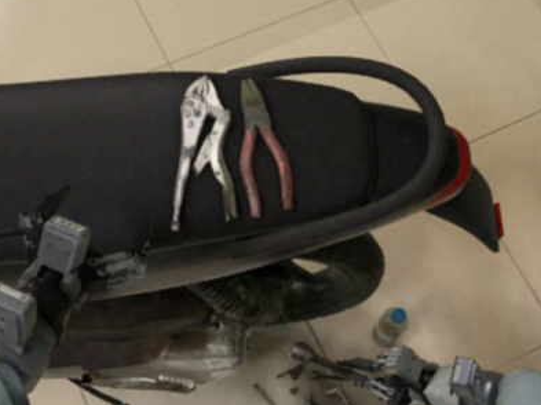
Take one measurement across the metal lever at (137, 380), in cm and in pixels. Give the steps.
Actual size ≈ 20.9 cm
Opposite edges: (81, 376), (195, 385)
Size in pixels = √((195 − 81)² + (385 − 376)²) = 114 px
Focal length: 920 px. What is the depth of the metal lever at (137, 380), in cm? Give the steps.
Depth = focal length × actual size / size in pixels = 920 × 20.9 / 114 = 168.7 cm
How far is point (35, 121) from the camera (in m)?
1.30
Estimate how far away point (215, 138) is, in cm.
123.8
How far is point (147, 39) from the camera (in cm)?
230.1
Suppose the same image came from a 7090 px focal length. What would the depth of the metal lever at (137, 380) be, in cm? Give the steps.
Depth = focal length × actual size / size in pixels = 7090 × 20.9 / 114 = 1299.8 cm
